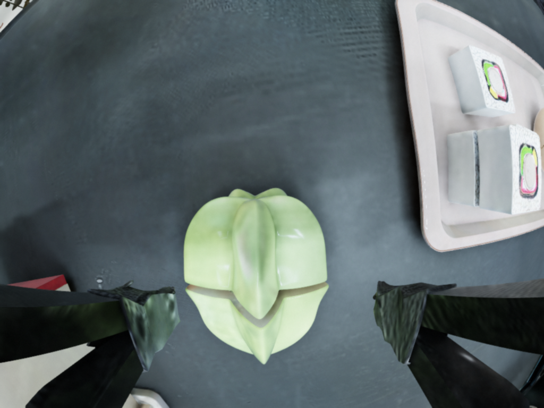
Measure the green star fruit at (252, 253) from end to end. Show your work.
Actual size: about 3.5 cm
Opposite edges: (219, 197), (277, 295)
Apparent size = sqrt((277 - 219)^2 + (295 - 197)^2) = 114 px
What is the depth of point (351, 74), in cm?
9.6
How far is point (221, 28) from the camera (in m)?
0.09
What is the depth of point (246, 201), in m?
0.07
